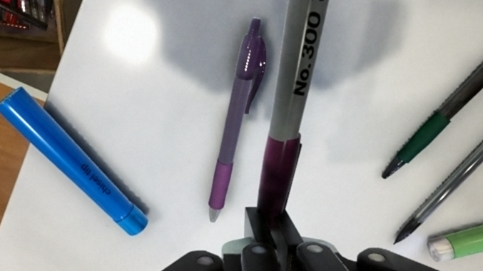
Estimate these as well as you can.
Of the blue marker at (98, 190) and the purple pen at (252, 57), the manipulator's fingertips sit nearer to the purple pen.
